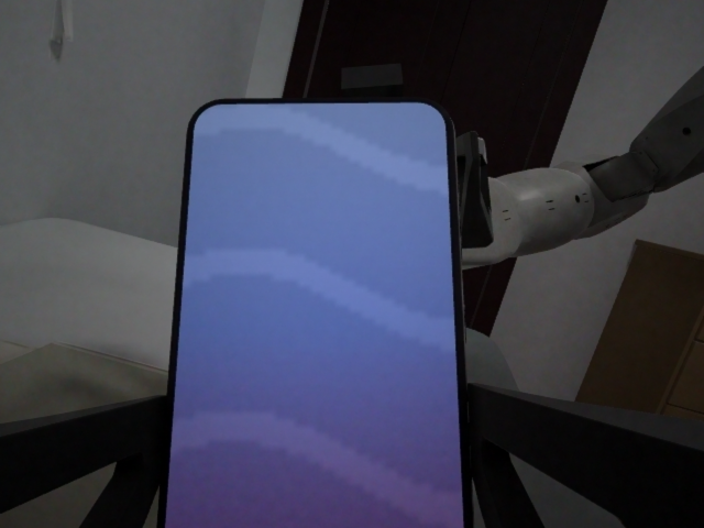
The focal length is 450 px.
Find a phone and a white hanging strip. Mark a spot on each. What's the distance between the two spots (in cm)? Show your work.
Phone: pixel (373, 388), depth ≈ 10.1 cm
White hanging strip: pixel (65, 10), depth ≈ 68.1 cm
Offset across the image ≈ 60.4 cm
Depth offset = 68.1 − 10.1 = 58.0 cm
Distance = √(offset across the image² + depth offset²) = √(60.4² + 58.0²) = 83.7 cm
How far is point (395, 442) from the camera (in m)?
0.099
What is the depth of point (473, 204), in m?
0.231
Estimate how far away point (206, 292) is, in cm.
10.6
